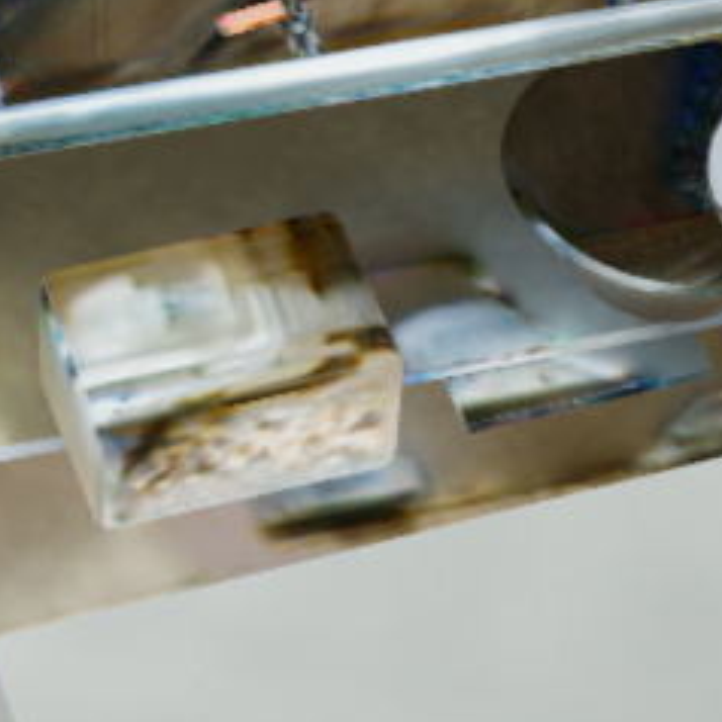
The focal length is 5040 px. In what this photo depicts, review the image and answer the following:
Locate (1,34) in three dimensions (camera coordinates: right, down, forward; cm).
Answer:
(-27.8, -25.2, 389.2)

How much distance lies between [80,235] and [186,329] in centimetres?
29.3

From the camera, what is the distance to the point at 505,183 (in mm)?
4543

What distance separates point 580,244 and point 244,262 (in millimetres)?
368

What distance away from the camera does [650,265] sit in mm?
4480

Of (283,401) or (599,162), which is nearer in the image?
(283,401)

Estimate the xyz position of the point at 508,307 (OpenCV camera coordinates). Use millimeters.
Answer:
(130, -47, 4450)

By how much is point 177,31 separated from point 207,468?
0.457 meters

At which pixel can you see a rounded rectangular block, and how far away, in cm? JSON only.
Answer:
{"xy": [198, 356], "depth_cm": 420.7}

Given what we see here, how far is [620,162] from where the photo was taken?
4.545 metres

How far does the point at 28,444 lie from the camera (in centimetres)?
433.6

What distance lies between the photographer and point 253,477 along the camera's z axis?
4269mm

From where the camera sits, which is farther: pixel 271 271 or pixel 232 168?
pixel 232 168

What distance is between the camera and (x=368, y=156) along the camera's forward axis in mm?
4558

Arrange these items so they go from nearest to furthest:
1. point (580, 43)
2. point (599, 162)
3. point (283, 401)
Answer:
1. point (580, 43)
2. point (283, 401)
3. point (599, 162)

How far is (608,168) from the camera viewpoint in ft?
14.901

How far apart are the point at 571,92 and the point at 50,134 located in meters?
0.820

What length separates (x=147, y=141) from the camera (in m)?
4.560
